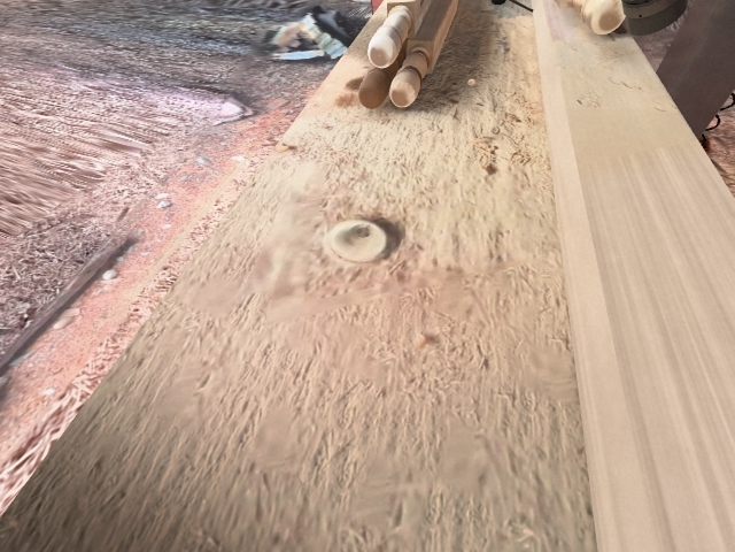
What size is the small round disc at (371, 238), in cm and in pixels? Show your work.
Real size ~ 10.4 cm
Opposite edges: (329, 238), (398, 238)
Size in pixels = 398 - 329 = 69 px
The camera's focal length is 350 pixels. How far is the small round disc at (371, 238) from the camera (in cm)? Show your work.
Depth = focal length * real size / size in pixels = 350 * 10.4 / 69 = 52.8 cm
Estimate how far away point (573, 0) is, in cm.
77.5
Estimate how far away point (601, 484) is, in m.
0.301
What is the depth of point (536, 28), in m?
1.035
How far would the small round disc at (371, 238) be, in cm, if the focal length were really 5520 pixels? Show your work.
Depth = focal length * real size / size in pixels = 5520 * 10.4 / 69 = 832.0 cm
